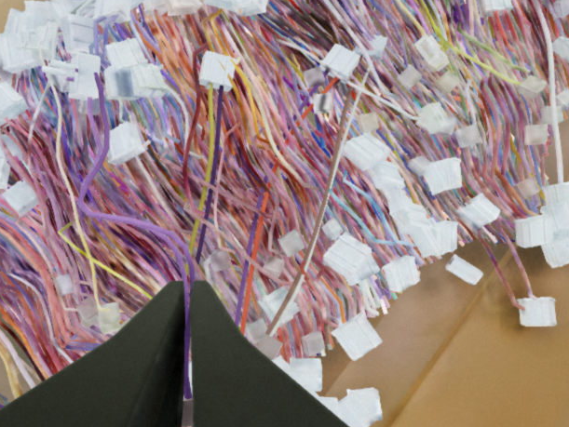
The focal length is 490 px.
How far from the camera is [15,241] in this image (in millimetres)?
143

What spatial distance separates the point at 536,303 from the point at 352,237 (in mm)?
66

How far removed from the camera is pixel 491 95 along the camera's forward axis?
7.21 inches

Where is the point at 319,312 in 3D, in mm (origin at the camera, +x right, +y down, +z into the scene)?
(10, 30, 151)

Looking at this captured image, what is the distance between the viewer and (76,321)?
0.142 meters

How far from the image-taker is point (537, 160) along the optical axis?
18.3cm

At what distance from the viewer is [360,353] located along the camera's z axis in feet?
0.473

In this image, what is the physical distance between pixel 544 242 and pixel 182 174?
0.118 meters

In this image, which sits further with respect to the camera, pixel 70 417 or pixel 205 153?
pixel 205 153

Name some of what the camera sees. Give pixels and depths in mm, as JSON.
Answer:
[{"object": "white plastic housing", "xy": [338, 62], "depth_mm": 164}]

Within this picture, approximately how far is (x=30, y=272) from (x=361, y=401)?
0.108 m

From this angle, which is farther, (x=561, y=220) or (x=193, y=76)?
(x=561, y=220)

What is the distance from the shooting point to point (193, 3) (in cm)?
15.0

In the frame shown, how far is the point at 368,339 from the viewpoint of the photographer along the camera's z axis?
145mm

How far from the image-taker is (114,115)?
0.143m

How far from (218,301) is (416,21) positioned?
0.135 metres

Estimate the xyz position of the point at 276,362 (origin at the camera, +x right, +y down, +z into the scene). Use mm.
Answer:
(-3, 42, 137)

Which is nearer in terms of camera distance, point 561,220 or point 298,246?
point 298,246
